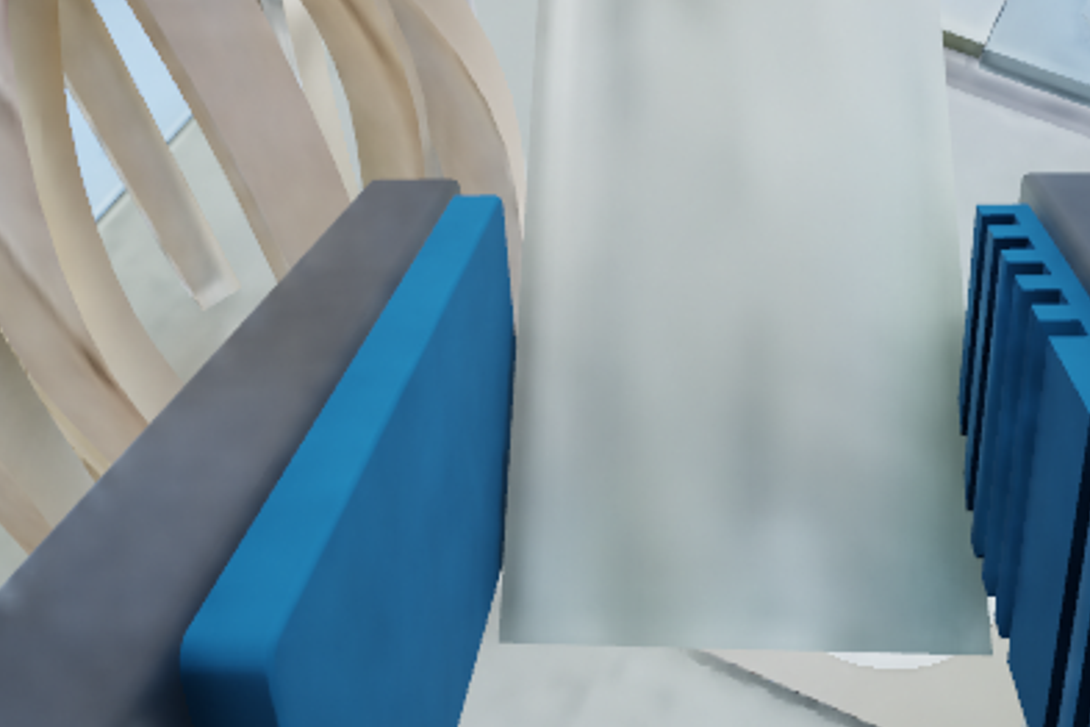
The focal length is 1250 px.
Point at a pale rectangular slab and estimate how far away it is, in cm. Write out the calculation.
Location: (689, 373)
Edge pixels: (527, 197), (954, 197)
Size in the image = 954 - 527 = 427 px
True size ≈ 3.1 cm
Depth = focal length * true size / size in the image = 1250 * 3.1 / 427 = 9.1 cm
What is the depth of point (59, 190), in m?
0.21
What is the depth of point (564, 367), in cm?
8.3
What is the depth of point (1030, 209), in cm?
7.7
